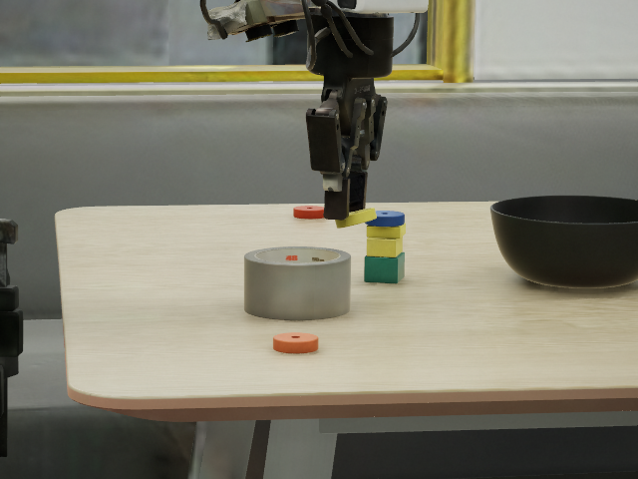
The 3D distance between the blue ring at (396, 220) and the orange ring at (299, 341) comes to 1.0 feet.
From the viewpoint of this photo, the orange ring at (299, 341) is 5.7 feet away.
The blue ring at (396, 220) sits 6.7 feet from the camera.
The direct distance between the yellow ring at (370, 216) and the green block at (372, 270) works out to 0.4 feet.
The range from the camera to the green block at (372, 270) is 6.7 feet.
